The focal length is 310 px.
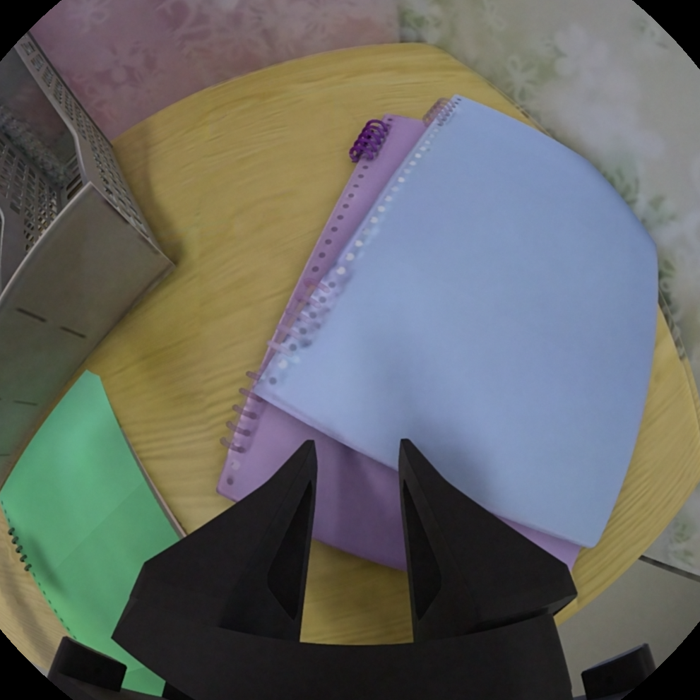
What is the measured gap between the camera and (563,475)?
0.128 metres

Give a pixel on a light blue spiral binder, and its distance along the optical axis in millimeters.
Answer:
(455, 339), 149 millimeters

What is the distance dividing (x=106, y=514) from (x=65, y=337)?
0.387 ft

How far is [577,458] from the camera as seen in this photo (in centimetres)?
12.9

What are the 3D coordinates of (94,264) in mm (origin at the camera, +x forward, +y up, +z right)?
(126, 47, -143)

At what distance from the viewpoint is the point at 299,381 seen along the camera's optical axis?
14.5 cm

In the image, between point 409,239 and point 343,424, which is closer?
point 343,424

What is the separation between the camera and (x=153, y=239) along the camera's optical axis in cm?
17.7

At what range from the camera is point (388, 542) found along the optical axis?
13.2 centimetres

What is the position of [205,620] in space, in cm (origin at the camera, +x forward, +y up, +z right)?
(3.0, -4.0, -2.1)

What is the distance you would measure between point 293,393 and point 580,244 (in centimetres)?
20.4

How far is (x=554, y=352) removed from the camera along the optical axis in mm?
144

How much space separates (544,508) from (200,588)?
0.526 ft

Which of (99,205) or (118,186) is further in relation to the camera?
(118,186)

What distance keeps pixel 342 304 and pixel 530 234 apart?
0.127 metres

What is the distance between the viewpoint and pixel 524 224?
0.533 ft

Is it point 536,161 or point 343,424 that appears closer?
point 343,424

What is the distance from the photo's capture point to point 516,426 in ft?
0.449
